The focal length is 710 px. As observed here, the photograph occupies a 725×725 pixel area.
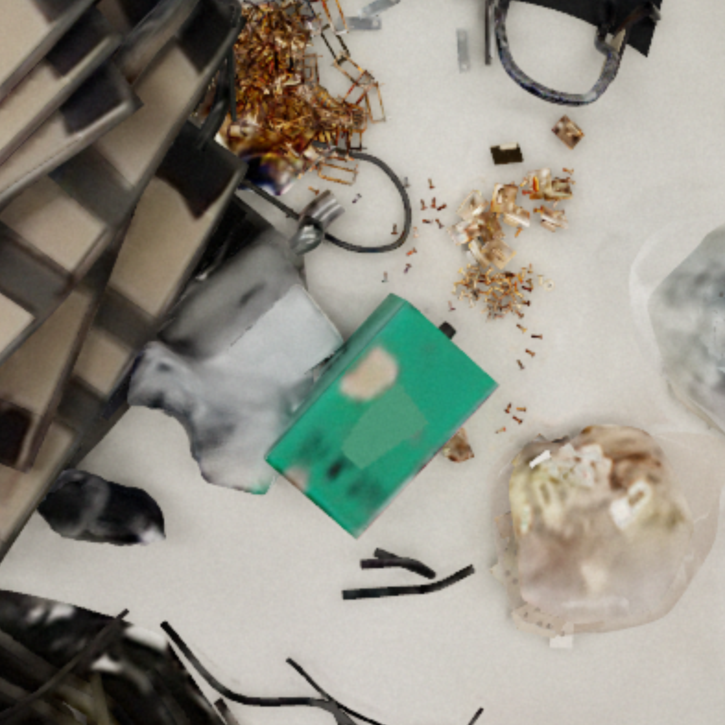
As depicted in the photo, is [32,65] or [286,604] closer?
[32,65]

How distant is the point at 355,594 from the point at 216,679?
146 millimetres

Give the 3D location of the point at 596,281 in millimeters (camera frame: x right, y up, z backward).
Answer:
(205, 72, -624)

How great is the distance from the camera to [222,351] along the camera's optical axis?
1.850 feet

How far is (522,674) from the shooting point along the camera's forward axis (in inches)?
26.69

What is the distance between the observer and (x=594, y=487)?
1.983 feet

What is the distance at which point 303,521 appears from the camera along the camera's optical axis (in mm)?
636

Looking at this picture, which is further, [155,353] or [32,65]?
[155,353]

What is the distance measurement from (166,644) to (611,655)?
15.89 inches

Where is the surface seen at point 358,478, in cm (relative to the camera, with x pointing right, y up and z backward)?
(-0.3, -8.4, -52.9)

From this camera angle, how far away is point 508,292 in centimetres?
61.1

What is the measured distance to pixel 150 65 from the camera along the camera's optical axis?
45.6cm

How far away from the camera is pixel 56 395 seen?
500mm

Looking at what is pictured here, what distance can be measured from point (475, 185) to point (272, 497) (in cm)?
32.3

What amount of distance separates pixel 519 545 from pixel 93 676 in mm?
379

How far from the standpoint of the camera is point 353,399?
51.9 centimetres

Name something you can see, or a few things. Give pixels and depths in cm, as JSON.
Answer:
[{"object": "green box", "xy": [421, 380], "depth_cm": 52.1}]

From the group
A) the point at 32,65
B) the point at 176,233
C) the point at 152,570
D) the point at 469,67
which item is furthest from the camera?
the point at 152,570
